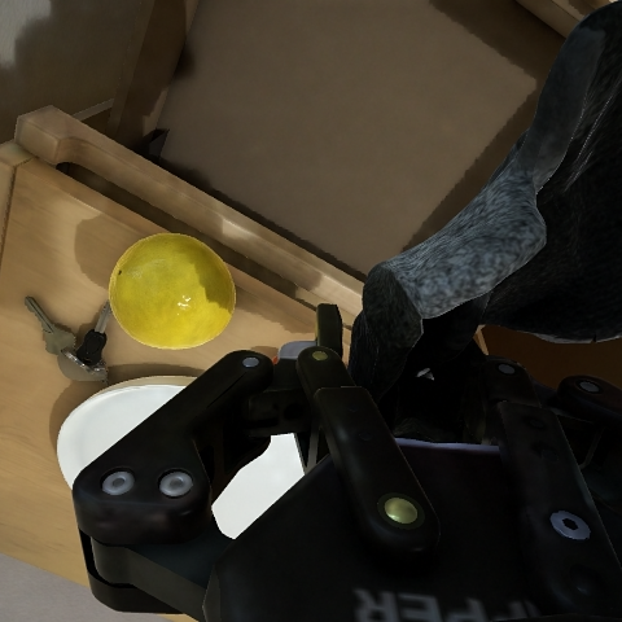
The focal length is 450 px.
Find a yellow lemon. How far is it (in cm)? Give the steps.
Pixel: (188, 309)
Edge pixels: (108, 291), (235, 291)
Span in pixels = 235 - 108 = 127 px
Real span ≈ 6.7 cm
Depth = focal length · real span / span in pixels = 450 · 6.7 / 127 = 23.7 cm
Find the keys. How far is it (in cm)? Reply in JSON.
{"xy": [55, 333], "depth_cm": 33.0}
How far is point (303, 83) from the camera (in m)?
0.38
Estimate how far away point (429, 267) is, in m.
0.10
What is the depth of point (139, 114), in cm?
35.8
